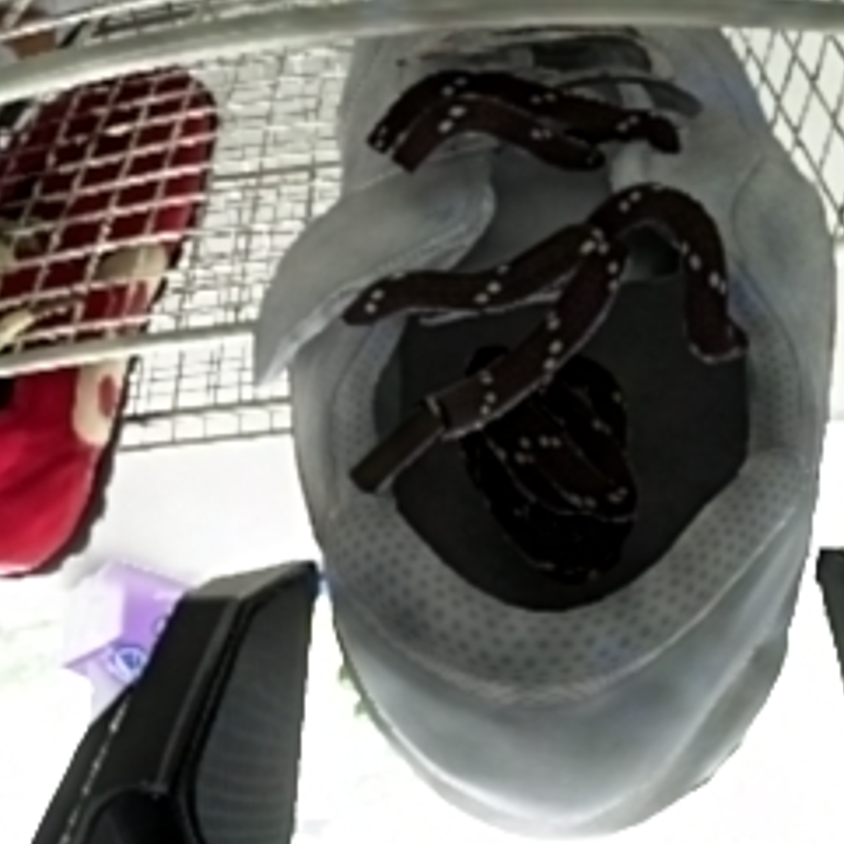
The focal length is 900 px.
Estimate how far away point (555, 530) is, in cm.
10.8
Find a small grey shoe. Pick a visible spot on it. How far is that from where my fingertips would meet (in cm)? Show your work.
Where the fingertips would meet: at (570, 566), depth: about 11.2 cm
Small grey shoe: at (527, 443), depth: about 9.8 cm
Forward = object depth - fingertip depth = 9.8 - 11.2 = -1.4 cm
Right of the fingertips: about -0.5 cm
Down from the fingertips: about -1.4 cm
Distance = sqrt(forward^2 + right^2 + down^2) = sqrt((-1.4)^2 + (-0.5)^2 + (-1.4)^2) = 2.0 cm
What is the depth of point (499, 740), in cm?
6.9
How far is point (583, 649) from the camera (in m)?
0.07
